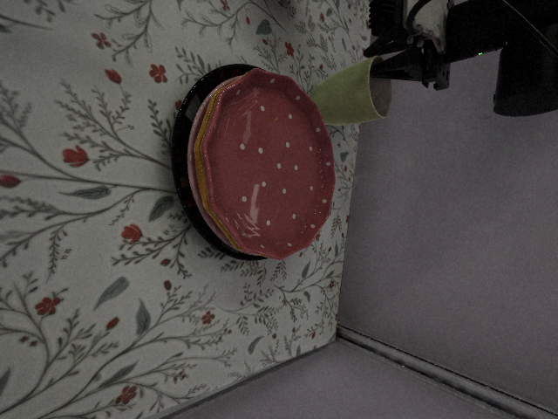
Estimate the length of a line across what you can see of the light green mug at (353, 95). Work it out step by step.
Real span ≈ 7.9 cm
Edges: (342, 68), (364, 122)
Span in the image = √((364 - 342)² + (122 - 68)²) = 58 px
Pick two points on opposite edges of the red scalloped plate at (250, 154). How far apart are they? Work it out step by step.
Real span ≈ 19.6 cm
Edges: (254, 68), (283, 259)
Span in the image = √((283 - 254)² + (259 - 68)²) = 193 px
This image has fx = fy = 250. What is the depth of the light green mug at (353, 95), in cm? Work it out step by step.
Distance from the camera = focal length × real span / span in the image = 250 × 7.9 / 58 = 34.1 cm
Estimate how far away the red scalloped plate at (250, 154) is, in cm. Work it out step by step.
Distance from the camera = focal length × real span / span in the image = 250 × 19.6 / 193 = 25.4 cm
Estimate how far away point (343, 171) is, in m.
0.484
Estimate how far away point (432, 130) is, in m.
0.489
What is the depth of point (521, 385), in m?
0.360
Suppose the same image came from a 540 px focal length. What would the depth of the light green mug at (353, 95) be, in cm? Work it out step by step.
Distance from the camera = focal length × real span / span in the image = 540 × 7.9 / 58 = 73.6 cm
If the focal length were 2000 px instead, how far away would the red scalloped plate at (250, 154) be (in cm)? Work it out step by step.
Distance from the camera = focal length × real span / span in the image = 2000 × 19.6 / 193 = 203.1 cm
